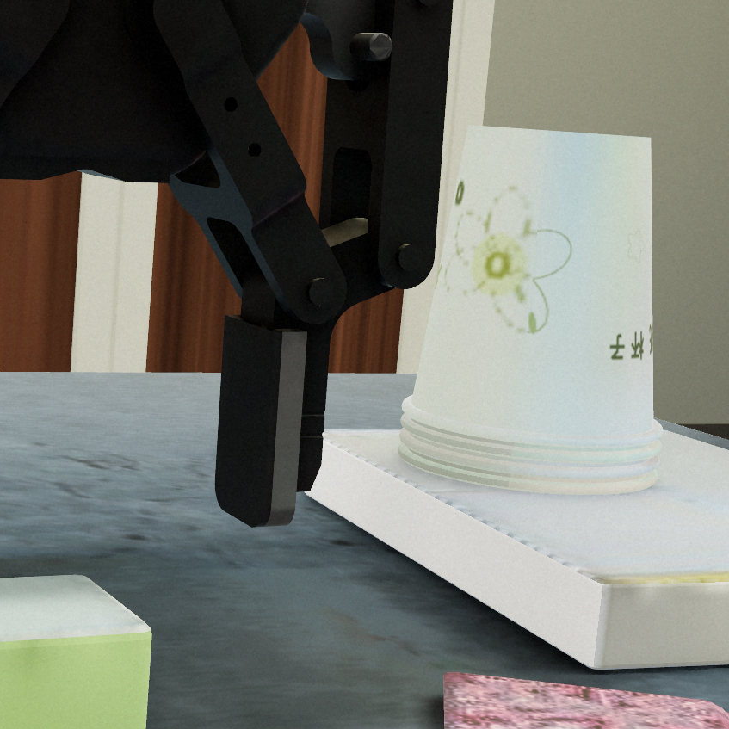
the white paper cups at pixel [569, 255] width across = 6.3 cm
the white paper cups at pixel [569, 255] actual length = 8.9 cm
